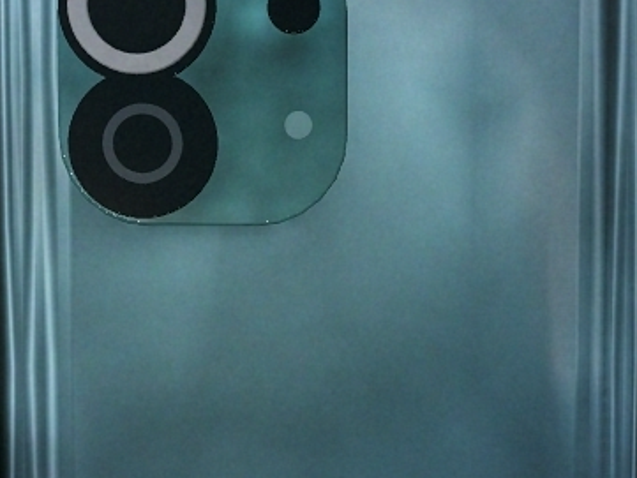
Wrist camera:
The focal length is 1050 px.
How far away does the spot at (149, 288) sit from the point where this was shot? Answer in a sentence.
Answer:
The distance between the lens and the spot at (149, 288) is 11.6 centimeters.
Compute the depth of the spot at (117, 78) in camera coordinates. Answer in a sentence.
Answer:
Measured from the camera, the spot at (117, 78) is 11.4 centimeters away.
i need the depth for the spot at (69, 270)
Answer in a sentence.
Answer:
Measured from the camera, the spot at (69, 270) is 11.6 centimeters away.
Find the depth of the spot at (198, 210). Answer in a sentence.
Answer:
From the lens, the spot at (198, 210) is about 11.5 centimeters away.
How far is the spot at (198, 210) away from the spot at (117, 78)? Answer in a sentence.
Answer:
The vector from the spot at (198, 210) to the spot at (117, 78) has a length of 1.7 centimeters.
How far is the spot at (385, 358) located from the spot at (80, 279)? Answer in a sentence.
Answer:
The actual distance between the spot at (385, 358) and the spot at (80, 279) is close to 3.5 centimeters.
